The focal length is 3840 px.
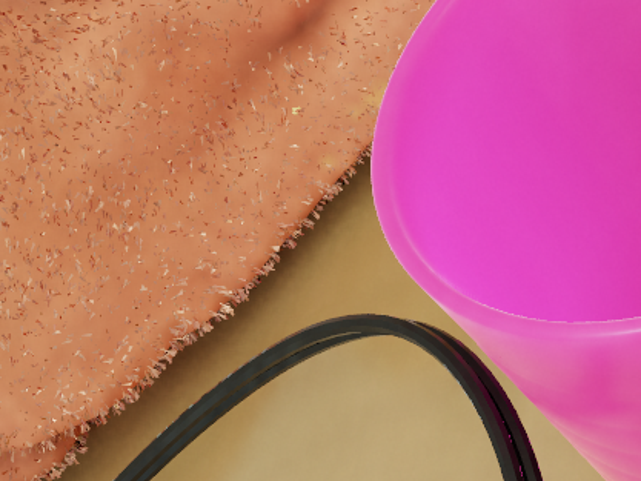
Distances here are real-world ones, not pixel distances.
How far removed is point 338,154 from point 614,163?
0.314 feet

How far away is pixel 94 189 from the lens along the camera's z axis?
56.9cm

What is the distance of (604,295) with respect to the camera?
0.487m

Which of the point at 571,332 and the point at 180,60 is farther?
the point at 180,60

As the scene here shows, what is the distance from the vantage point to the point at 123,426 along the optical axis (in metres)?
0.570

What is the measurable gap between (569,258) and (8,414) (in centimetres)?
10.6

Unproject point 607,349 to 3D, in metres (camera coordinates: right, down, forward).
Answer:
(0.031, 0.012, 0.418)

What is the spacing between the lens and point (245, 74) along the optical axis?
57.9 cm

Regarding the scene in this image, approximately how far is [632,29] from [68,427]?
123mm

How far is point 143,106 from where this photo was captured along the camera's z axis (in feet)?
1.874

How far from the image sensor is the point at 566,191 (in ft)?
1.575

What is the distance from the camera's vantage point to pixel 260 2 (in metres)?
0.578

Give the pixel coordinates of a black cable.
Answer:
[280, 355]

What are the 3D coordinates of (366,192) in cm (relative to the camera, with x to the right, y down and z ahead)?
(0.7, -0.7, 57.9)

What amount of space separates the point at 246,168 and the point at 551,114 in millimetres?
101

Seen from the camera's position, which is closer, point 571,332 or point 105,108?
point 571,332

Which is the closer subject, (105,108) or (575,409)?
(575,409)

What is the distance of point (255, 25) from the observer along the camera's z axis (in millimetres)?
579
